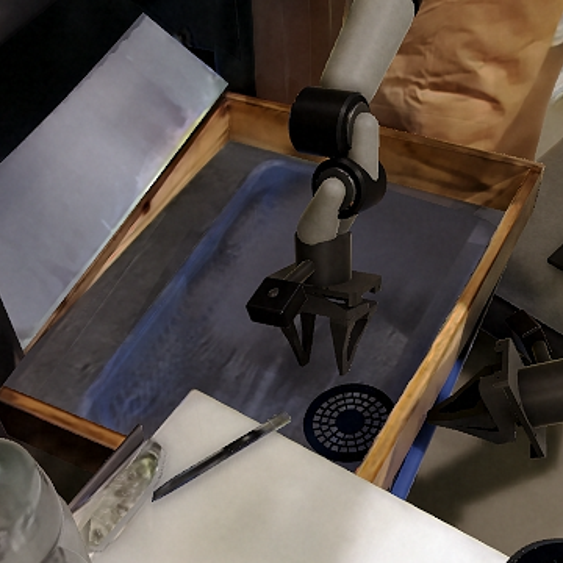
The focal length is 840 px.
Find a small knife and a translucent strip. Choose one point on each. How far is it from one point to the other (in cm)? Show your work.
Small knife: pixel (215, 457), depth ≈ 68.3 cm
Translucent strip: pixel (136, 479), depth ≈ 66.5 cm
Difference across the image ≈ 6.2 cm
Depth difference = 68.3 - 66.5 = 1.8 cm
Straight-line distance = sqrt(difference across the image^2 + depth difference^2) = sqrt(6.2^2 + 1.8^2) = 6.5 cm
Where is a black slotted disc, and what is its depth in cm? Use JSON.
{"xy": [355, 421], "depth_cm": 87.7}
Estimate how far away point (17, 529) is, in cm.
40.0
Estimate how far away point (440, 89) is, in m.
1.26
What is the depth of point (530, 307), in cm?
111.3
